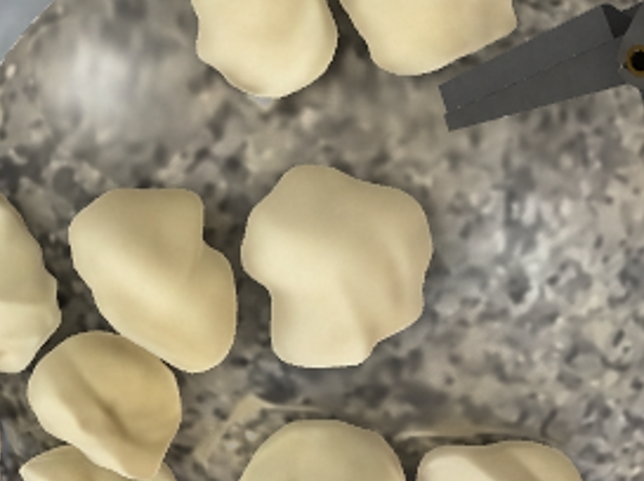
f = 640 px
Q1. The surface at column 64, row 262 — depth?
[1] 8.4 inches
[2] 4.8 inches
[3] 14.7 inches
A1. [1] 8.4 inches

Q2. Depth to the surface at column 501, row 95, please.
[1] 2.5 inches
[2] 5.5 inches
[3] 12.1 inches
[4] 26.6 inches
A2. [2] 5.5 inches

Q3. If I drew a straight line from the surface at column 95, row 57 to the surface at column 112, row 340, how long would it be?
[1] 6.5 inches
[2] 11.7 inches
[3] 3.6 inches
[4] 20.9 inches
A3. [3] 3.6 inches

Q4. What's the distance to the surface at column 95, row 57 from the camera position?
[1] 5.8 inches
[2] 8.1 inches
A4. [2] 8.1 inches

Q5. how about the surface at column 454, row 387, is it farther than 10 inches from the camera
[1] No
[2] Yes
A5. [1] No

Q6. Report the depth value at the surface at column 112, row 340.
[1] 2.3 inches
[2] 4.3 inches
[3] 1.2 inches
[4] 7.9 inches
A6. [4] 7.9 inches

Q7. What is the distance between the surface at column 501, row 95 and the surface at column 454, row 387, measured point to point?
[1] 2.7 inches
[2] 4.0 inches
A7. [2] 4.0 inches

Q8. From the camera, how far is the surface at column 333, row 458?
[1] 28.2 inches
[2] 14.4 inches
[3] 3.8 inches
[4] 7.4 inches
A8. [4] 7.4 inches

